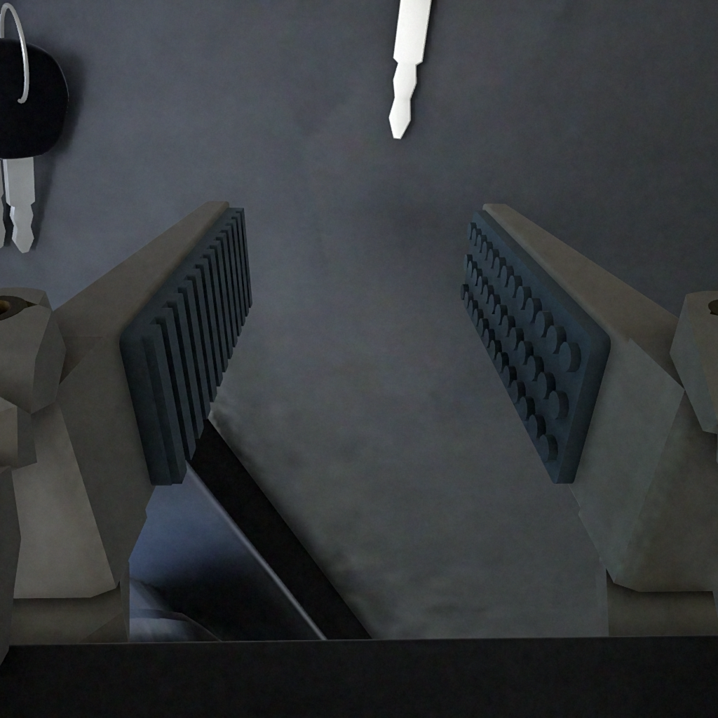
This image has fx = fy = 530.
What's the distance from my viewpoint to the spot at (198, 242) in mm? 77 mm.
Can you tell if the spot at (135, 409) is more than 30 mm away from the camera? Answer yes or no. Yes.
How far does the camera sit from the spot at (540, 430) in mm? 63 mm.
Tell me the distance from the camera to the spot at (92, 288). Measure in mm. 59 mm.
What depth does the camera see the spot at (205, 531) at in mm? 193 mm.
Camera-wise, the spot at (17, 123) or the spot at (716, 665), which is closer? The spot at (716, 665).
